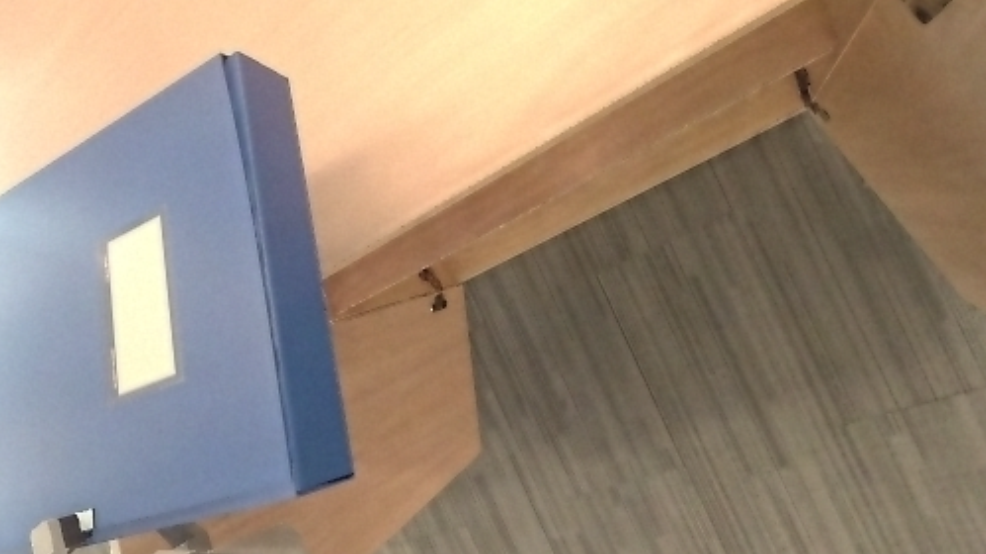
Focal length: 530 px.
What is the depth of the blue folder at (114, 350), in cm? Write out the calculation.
Physical size ≈ 23.3 cm
Opposite edges: (80, 144), (145, 532)
Apparent size = √((145 - 80)² + (532 - 144)²) = 393 px
Depth = focal length × physical size / apparent size = 530 × 23.3 / 393 = 31.4 cm
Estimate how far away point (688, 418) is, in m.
1.23
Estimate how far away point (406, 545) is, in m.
1.61
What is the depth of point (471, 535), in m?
1.51
